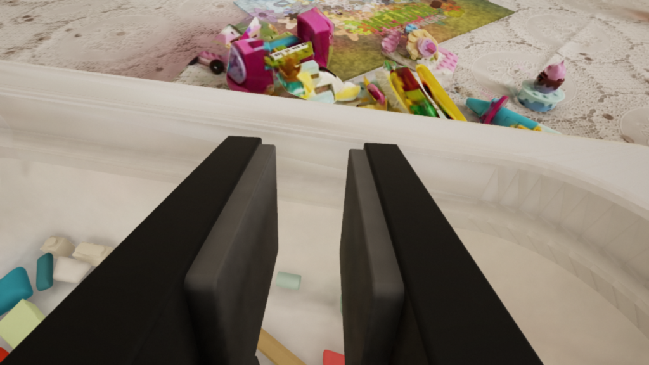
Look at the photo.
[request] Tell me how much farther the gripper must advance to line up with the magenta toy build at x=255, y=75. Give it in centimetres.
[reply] I'd say 16.1 centimetres.
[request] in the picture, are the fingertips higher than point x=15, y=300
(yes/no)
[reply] Yes.
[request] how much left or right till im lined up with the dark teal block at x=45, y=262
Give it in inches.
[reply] Roughly 5.1 inches to the left for the dark teal block at x=45, y=262.
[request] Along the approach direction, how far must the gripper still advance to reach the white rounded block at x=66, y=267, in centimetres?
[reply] 5.2 centimetres forward.
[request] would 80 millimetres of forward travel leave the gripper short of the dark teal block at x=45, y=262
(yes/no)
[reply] No.
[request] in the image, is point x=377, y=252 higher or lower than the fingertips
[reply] Point x=377, y=252 is lower in the image.
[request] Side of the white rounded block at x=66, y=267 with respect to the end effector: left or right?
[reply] Easy: left.
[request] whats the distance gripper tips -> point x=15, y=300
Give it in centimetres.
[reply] roughly 15.5 centimetres
